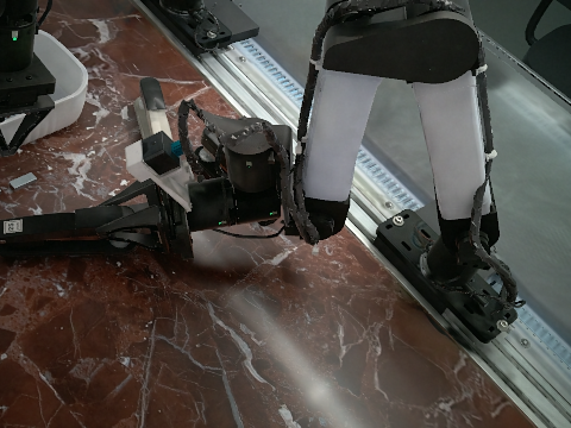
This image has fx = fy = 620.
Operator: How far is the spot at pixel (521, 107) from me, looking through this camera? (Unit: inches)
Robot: Along the camera's viewing axis, the spot at pixel (521, 107) is 44.1 inches out.
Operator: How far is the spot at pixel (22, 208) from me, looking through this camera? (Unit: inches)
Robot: Along the camera's viewing axis, the spot at pixel (22, 208) is 29.4 inches out.
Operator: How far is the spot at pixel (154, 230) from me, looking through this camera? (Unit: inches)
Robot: Along the camera's viewing axis, the spot at pixel (154, 230) is 26.6 inches out.
